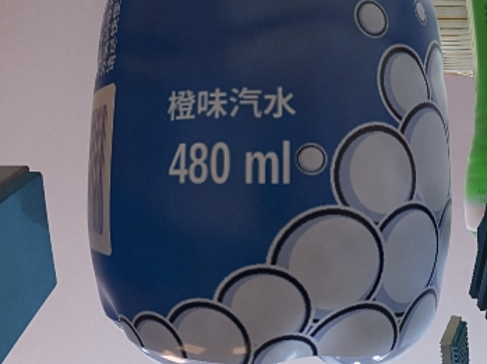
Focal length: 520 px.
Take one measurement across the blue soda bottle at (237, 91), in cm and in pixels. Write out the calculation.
Physical size ≈ 5.6 cm
Opposite edges: (93, 91), (446, 91)
Size in the image = 446 − 93 = 353 px
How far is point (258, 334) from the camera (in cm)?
6.6
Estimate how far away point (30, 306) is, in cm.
7.5
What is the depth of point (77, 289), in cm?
109.4
